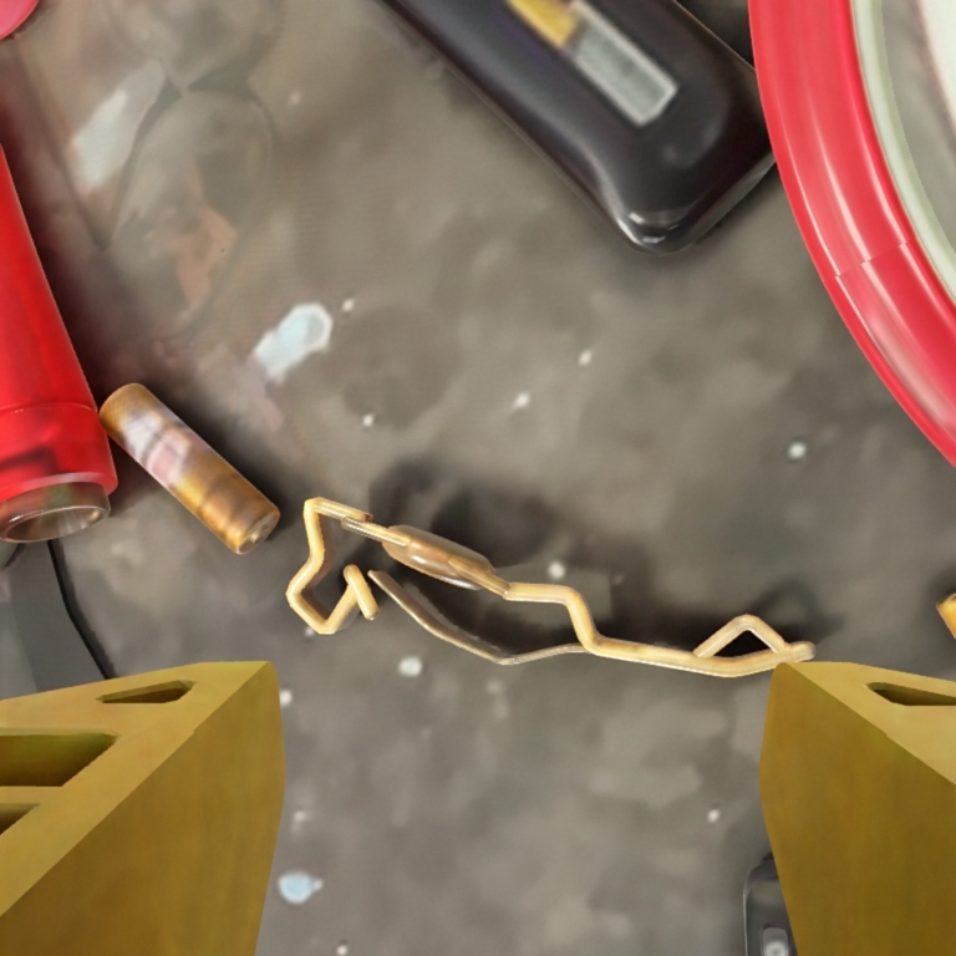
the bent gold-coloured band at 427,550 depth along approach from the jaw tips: 11.9 centimetres
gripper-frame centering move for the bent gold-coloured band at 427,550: Left 1.4 centimetres, down 5.0 centimetres
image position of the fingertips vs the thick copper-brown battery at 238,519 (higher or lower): Lower
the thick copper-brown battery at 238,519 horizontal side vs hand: Left
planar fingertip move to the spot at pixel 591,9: Right 2.1 centimetres, up 5.1 centimetres
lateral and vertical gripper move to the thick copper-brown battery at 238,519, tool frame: Left 5.8 centimetres, down 5.4 centimetres
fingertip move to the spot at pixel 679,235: Right 3.9 centimetres, up 0.8 centimetres, forward 15.0 centimetres
